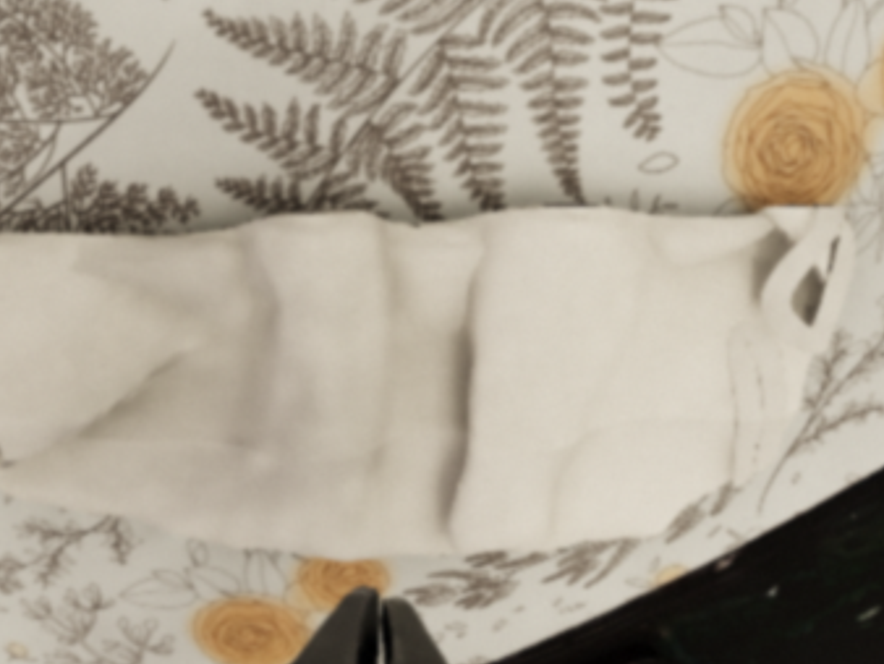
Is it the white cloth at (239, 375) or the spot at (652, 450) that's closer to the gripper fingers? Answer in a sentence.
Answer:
The white cloth at (239, 375) is the nearer one.
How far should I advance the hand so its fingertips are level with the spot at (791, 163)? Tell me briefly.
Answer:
Close to 90 millimetres.
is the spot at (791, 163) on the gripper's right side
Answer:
yes
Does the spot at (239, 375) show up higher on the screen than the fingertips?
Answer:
Yes.
